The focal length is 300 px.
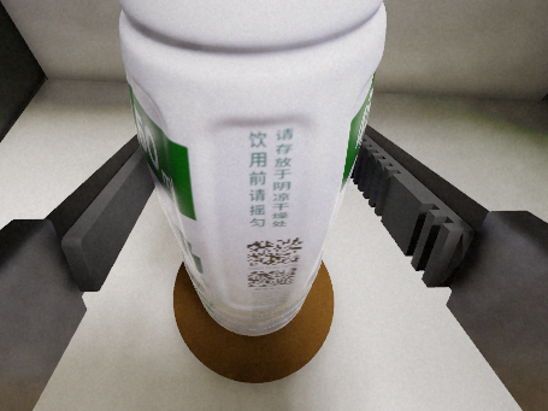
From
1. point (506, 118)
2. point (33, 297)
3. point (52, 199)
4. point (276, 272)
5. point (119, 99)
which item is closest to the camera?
point (33, 297)

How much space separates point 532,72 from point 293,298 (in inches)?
13.02

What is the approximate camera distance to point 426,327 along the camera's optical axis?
188 millimetres

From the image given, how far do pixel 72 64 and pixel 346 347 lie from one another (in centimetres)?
33.8

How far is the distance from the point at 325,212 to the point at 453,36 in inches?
11.06

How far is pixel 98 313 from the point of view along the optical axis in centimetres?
17.1

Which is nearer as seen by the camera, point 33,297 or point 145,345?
point 33,297

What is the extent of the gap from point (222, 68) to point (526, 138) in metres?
0.333

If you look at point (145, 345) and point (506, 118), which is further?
point (506, 118)

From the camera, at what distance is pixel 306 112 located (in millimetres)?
46

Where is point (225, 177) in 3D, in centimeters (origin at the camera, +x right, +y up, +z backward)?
(-0.9, 0.5, -5.4)

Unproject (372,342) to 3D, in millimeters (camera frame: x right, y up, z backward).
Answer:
(54, -77, -180)

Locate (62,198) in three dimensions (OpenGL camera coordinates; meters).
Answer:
(-0.160, 0.006, -0.209)

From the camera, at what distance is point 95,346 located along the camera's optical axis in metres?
0.162

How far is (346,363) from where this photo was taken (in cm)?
17.3

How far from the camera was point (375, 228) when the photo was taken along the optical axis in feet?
0.725

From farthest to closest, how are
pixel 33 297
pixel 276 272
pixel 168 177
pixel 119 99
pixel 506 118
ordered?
1. pixel 506 118
2. pixel 119 99
3. pixel 276 272
4. pixel 168 177
5. pixel 33 297

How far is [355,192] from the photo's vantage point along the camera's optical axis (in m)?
0.237

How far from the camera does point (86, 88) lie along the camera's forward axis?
27.7 cm

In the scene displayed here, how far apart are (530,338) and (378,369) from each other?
0.152 metres

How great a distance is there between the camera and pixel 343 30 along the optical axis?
0.136 ft

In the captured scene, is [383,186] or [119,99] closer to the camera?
[383,186]

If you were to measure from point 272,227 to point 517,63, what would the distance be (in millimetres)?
336
